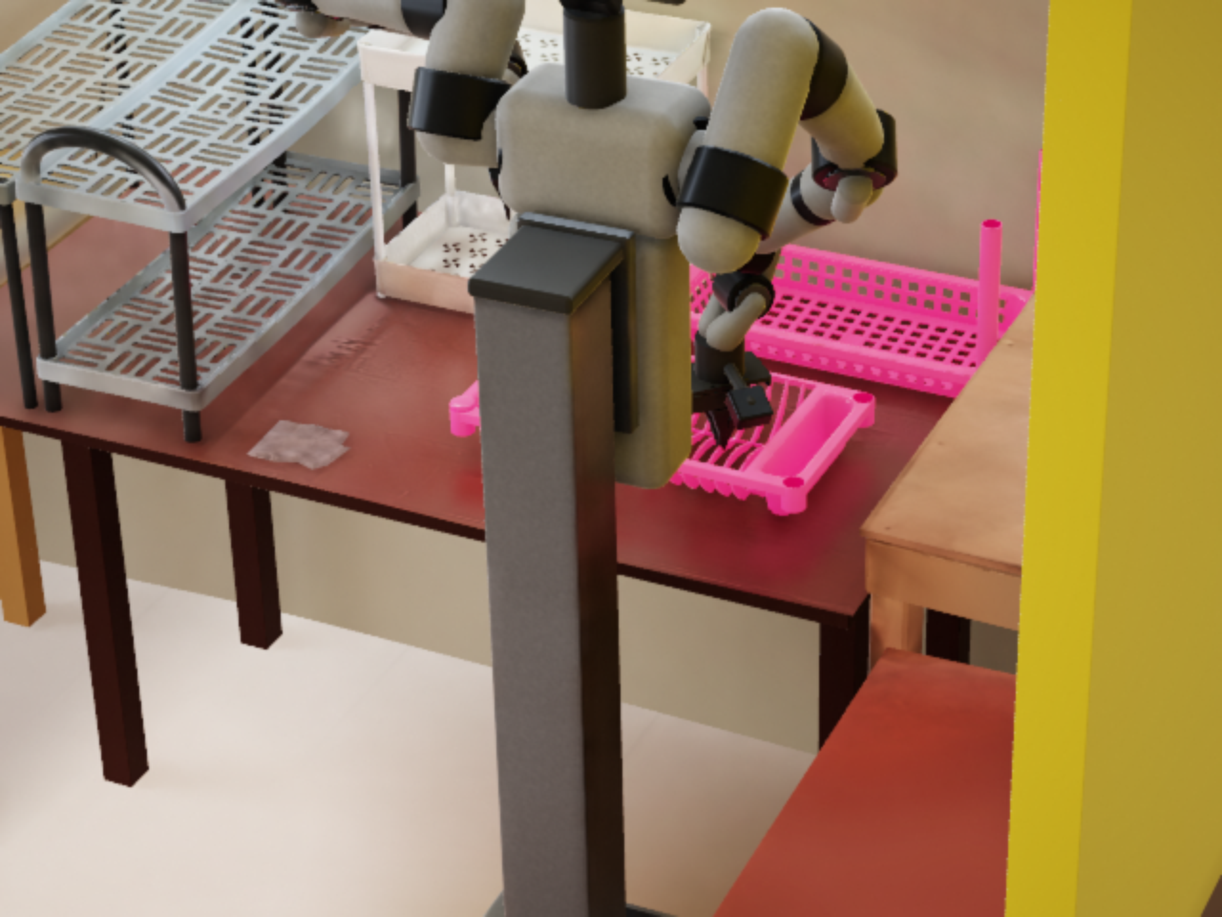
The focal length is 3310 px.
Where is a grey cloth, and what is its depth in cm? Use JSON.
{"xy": [279, 438], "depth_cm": 382.0}
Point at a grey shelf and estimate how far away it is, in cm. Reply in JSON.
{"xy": [119, 60], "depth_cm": 406.4}
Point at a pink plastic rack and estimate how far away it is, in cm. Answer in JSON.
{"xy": [984, 310], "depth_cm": 375.5}
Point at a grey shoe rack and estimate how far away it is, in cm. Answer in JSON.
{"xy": [60, 140], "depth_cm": 368.1}
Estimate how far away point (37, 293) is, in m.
3.81
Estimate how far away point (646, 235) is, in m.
3.21
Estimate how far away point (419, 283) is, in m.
4.08
